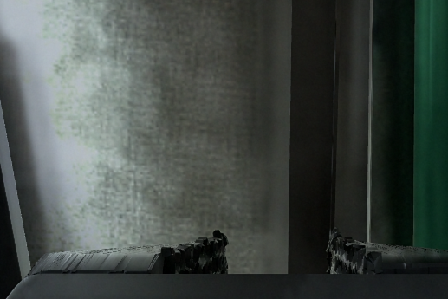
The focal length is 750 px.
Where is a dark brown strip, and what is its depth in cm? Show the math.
Pixel: (309, 65)
Edge pixels: (290, 80), (338, 81)
Size in the image = √((338 - 290)² + (81 - 80)²) = 48 px
Real size ≈ 1.4 cm
Depth = focal length · real size / size in the image = 750 · 1.4 / 48 = 21.9 cm
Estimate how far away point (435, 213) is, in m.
0.196
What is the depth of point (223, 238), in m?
0.179
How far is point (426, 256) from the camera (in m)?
0.114
